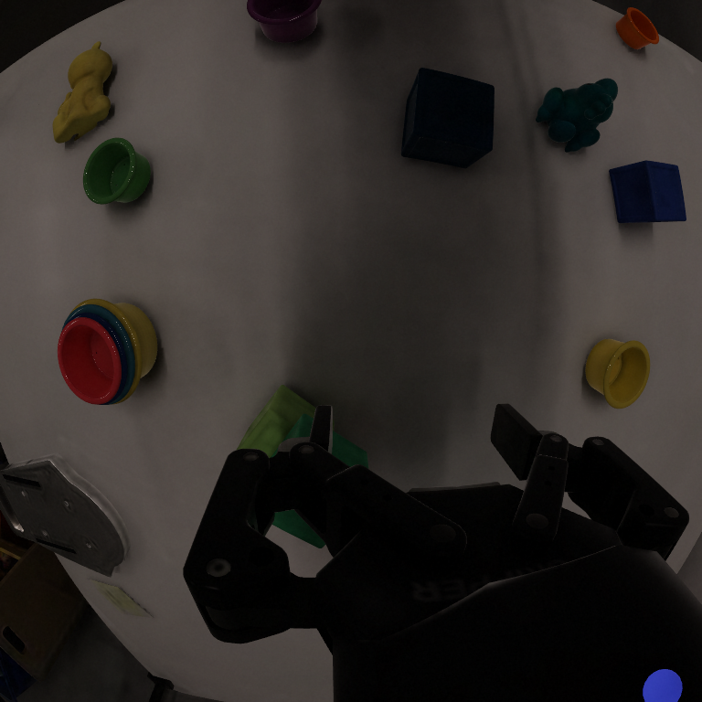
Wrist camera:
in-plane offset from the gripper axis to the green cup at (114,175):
23 centimeters left / 16 centimeters up
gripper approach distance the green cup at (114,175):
11 centimeters
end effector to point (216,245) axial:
11 centimeters
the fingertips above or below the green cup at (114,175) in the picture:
below
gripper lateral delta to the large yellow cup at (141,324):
20 centimeters left
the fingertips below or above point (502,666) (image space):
above
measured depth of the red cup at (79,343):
23 centimeters
